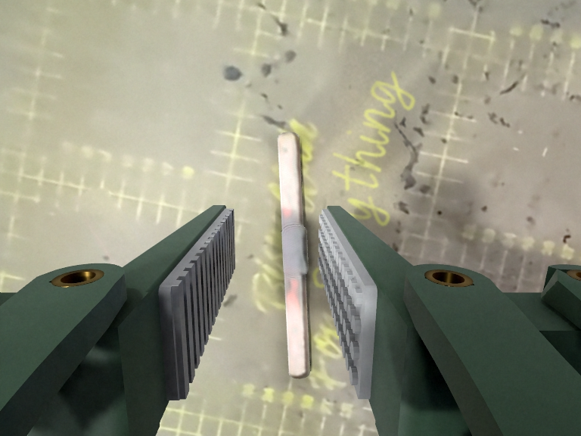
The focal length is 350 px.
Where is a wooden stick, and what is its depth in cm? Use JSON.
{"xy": [292, 205], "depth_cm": 17.4}
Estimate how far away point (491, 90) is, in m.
0.176
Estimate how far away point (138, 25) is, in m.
0.174
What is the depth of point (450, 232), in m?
0.179
